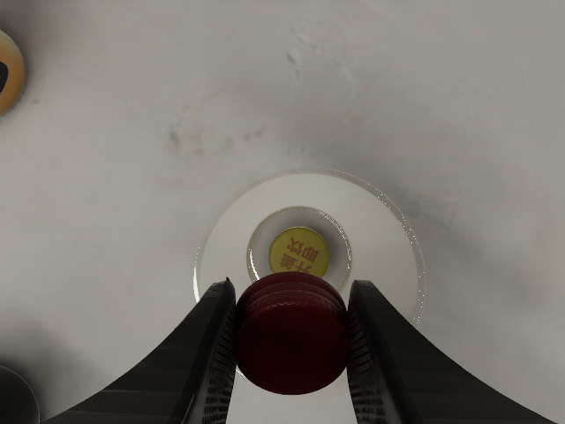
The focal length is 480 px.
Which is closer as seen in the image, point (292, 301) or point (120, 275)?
point (292, 301)

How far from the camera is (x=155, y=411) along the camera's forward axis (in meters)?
0.069

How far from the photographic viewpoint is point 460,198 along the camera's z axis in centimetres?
25.2

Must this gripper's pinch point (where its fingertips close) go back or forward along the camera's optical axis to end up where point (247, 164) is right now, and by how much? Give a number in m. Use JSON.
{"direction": "forward", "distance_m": 0.126}

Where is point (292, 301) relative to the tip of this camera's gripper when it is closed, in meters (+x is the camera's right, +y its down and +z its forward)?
(0.000, -0.005, -0.016)

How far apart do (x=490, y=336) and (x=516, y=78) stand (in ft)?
0.436

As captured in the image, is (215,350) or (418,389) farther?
(215,350)

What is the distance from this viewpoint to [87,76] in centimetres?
25.3

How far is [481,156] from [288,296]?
0.179m

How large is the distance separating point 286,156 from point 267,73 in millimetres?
45

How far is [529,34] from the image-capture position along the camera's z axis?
0.829 feet

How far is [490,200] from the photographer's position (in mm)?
252

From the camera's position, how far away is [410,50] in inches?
9.95

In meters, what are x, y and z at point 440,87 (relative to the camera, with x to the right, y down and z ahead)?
(0.081, -0.065, 0.252)

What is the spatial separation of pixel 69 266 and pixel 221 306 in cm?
17.6

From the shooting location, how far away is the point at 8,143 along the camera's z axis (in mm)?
252

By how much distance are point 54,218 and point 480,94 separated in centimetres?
23.3

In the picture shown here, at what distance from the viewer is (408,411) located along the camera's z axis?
0.068 metres

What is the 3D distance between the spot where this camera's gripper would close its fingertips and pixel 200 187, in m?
0.139

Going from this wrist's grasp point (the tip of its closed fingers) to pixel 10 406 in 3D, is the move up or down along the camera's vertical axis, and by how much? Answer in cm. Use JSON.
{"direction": "down", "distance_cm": 6.8}

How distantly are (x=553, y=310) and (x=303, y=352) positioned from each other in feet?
0.624

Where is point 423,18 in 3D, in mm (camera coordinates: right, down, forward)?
(73, -101, 253)

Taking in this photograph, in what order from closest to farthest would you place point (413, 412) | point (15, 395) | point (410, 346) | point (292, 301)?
1. point (413, 412)
2. point (410, 346)
3. point (292, 301)
4. point (15, 395)

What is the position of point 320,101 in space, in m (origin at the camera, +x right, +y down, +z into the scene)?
(0.020, -0.058, 0.252)

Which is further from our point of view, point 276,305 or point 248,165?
point 248,165

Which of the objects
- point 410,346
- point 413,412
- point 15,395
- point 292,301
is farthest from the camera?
point 15,395

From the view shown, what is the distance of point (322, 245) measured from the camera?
0.233 m
